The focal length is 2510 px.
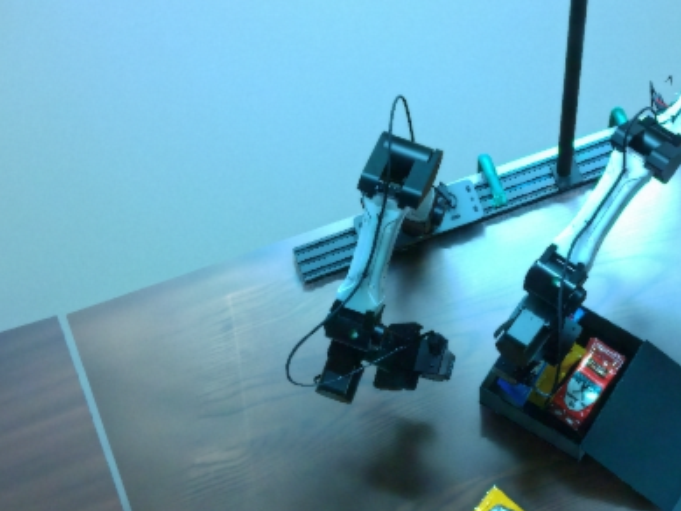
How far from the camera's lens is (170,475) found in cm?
387.2

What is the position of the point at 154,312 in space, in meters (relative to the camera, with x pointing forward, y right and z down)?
(3.958, -0.292, 0.090)

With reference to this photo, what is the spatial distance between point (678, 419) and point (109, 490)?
0.881 m

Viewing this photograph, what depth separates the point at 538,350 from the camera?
3.633m

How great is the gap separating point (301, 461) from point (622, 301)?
22.13 inches

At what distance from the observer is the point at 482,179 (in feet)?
13.145

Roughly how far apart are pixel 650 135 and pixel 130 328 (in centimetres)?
88.9

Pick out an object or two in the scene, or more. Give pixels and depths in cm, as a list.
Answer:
- red biscuit packet (576, 415): 382.4 cm

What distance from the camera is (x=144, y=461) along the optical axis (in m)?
3.880

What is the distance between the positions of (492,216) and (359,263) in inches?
18.57

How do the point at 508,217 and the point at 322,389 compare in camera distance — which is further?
the point at 508,217

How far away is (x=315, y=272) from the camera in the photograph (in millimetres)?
3953

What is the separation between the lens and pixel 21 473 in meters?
3.878

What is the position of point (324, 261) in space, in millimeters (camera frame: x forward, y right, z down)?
(3952, -25, 10)

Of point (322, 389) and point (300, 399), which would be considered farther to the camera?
point (300, 399)

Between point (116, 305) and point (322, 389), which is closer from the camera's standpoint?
point (322, 389)

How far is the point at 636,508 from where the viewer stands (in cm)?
382.4

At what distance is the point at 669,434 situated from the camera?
3.825 metres
